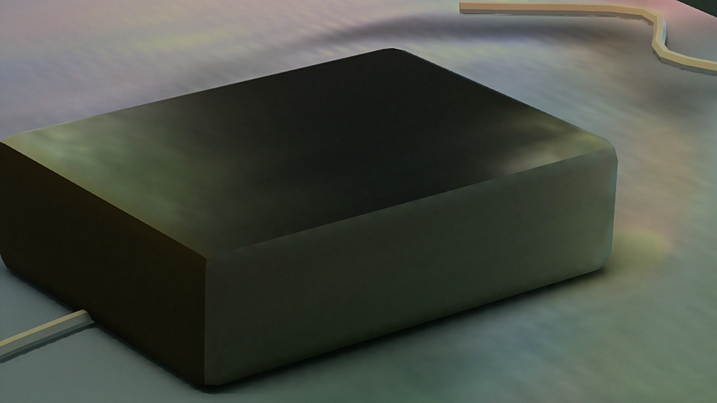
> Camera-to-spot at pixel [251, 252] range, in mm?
571
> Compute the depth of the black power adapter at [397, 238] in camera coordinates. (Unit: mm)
593
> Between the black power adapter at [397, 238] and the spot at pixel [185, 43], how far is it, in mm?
193
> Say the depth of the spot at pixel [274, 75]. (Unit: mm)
659
